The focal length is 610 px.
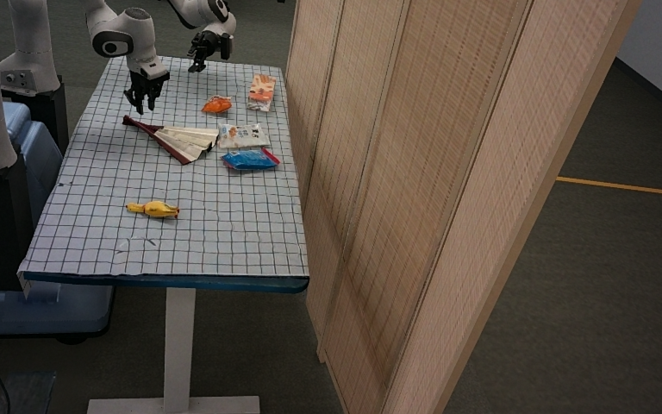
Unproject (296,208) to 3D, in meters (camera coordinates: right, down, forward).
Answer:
(-0.105, 0.004, 1.824)

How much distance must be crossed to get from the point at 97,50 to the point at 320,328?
49.69 inches

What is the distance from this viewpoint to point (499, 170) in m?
1.081

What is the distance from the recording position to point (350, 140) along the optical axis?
6.526 ft

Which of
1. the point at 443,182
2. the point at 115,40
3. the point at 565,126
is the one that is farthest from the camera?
the point at 115,40

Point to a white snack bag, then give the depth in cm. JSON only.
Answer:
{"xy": [251, 137], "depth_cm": 208.1}

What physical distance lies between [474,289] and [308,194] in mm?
1453

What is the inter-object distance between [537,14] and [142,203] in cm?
116.1

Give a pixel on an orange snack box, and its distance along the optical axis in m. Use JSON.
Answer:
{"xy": [256, 96], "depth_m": 2.287}

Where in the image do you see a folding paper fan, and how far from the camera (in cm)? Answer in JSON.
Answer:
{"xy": [191, 143], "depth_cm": 199.6}

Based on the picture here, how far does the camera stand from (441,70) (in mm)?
1437

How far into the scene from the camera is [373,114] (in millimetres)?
1780

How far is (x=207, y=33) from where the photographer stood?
2.203 meters

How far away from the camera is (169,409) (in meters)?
2.001

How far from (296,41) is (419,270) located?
1.303 metres

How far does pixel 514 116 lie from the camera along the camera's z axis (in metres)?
1.069

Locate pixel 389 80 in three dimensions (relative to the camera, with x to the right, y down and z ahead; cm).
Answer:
(16.1, -35.0, 167.7)

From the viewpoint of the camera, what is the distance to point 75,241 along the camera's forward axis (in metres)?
1.550

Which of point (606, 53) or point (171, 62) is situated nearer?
point (606, 53)

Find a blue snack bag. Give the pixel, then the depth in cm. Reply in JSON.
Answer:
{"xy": [234, 158], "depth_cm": 193.7}

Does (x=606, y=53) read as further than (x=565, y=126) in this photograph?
No

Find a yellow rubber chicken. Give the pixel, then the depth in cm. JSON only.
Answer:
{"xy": [156, 206], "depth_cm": 166.6}
